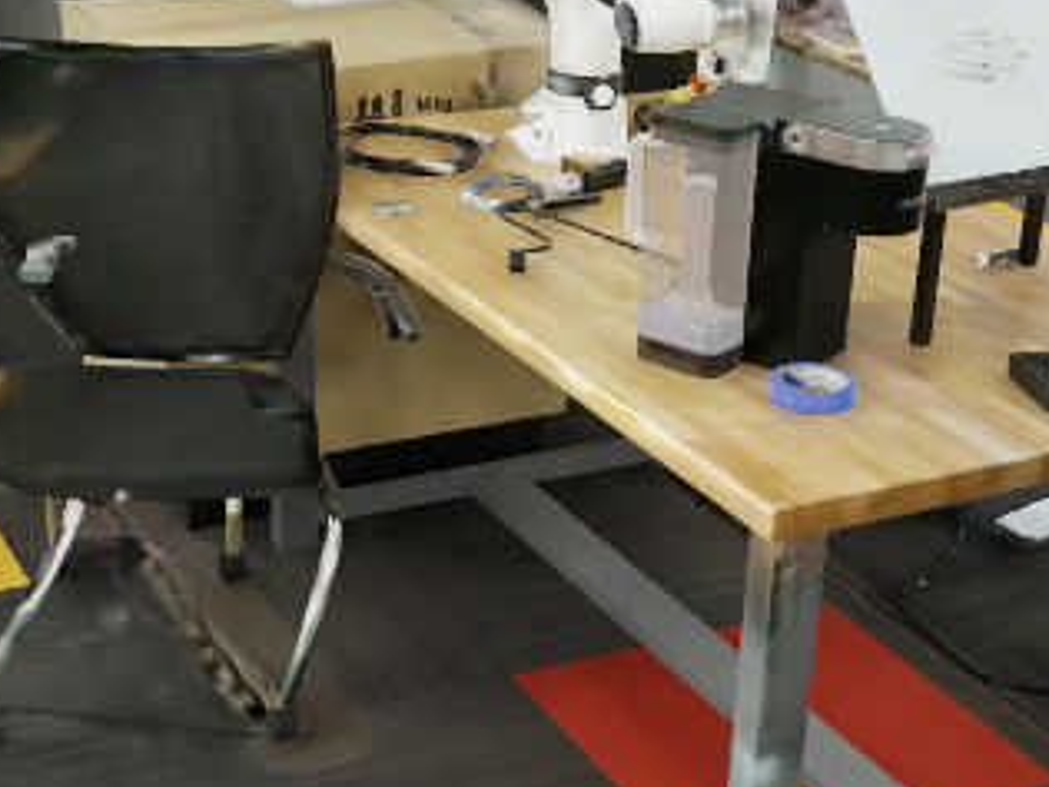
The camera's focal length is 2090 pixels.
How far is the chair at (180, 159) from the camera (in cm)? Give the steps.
Physical size ≈ 46.9 cm
Endpoints: (180, 47), (180, 361)
Size in the image = 361 - 47 = 314 px
Distance from the camera = focal length * physical size / size in the image = 2090 * 46.9 / 314 = 312.2 cm
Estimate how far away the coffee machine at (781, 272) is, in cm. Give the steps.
Physical size ≈ 32.7 cm
Endpoints: (760, 368), (820, 100)
Size in the image = sqrt((820 - 760)^2 + (368 - 100)^2) = 275 px
Distance from the camera = focal length * physical size / size in the image = 2090 * 32.7 / 275 = 248.5 cm
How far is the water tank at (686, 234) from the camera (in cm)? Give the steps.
Physical size ≈ 25.8 cm
Endpoints: (679, 348), (693, 136)
Size in the image = sqrt((693 - 679)^2 + (348 - 136)^2) = 212 px
Distance from the camera = focal length * physical size / size in the image = 2090 * 25.8 / 212 = 254.3 cm
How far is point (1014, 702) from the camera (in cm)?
330.7
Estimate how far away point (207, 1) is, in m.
3.817
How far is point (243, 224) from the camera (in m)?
3.123
